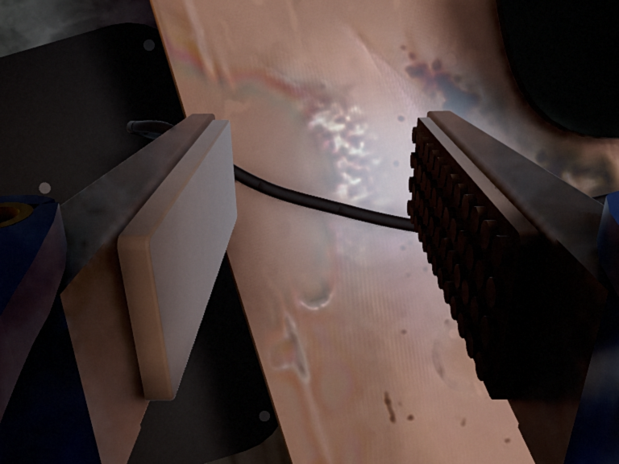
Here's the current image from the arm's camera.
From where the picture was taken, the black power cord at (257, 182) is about 26.0 centimeters away.
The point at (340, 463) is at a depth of 27.4 centimeters.
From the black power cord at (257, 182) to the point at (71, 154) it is 37.9 centimeters.
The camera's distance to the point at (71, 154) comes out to 55.7 centimeters.
